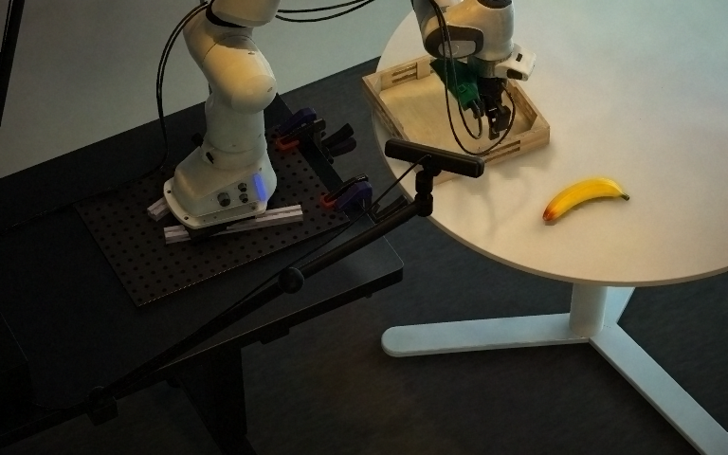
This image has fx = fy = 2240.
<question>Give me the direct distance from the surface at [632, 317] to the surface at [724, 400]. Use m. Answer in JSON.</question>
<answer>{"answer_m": 0.31}</answer>
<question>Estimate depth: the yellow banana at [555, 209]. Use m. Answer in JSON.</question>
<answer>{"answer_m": 4.42}</answer>
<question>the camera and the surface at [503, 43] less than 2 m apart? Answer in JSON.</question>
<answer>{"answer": false}</answer>
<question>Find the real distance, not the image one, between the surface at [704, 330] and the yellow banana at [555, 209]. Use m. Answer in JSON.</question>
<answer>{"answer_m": 0.95}</answer>
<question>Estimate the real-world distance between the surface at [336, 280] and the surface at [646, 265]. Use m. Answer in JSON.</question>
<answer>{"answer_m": 0.61}</answer>
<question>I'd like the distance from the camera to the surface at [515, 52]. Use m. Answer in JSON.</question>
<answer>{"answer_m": 4.32}</answer>
